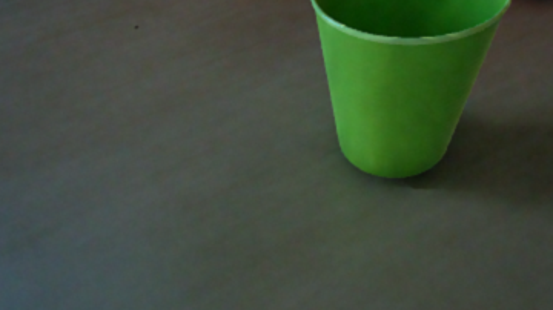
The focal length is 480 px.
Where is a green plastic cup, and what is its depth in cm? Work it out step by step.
Location: (406, 74)
Edges: (316, 17), (473, 85)
Size in the image = sqrt((473 - 316)**2 + (85 - 17)**2) = 171 px
True size ~ 6.7 cm
Depth = focal length * true size / size in the image = 480 * 6.7 / 171 = 18.8 cm
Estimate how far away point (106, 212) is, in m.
0.235
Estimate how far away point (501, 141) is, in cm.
24.4
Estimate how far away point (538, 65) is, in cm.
28.0
